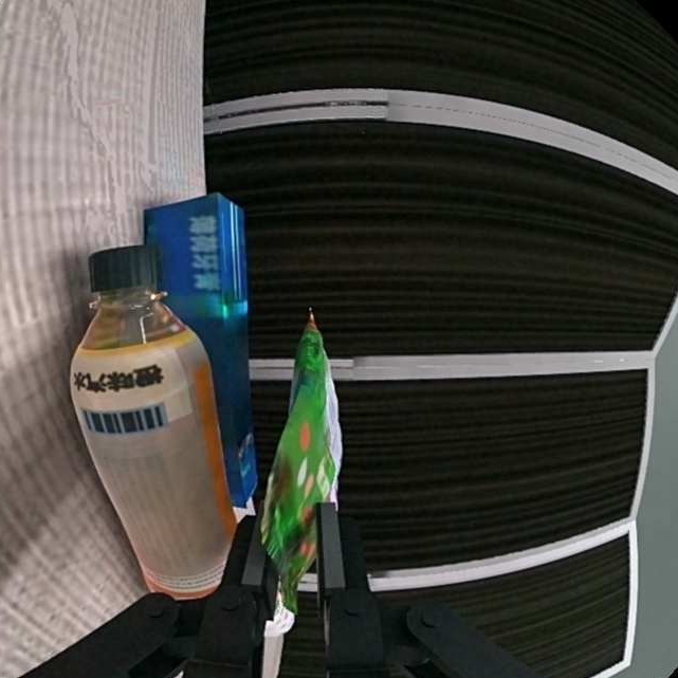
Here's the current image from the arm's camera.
Euclidean the orange drink bottle at pixel (121, 361)–the green snack bag at pixel (309, 427) = 67 millimetres.
Euclidean the spot at (166, 328)–the spot at (585, 115) = 691 millimetres.
Euclidean the spot at (529, 141)–the spot at (487, 509) = 747 millimetres.
Euclidean the spot at (672, 309)–the spot at (537, 245) = 526 millimetres.
the green snack bag at pixel (309, 427) camera distance = 89 millimetres.
farther of the spot at (529, 141) and the spot at (166, 328) = The spot at (529, 141).
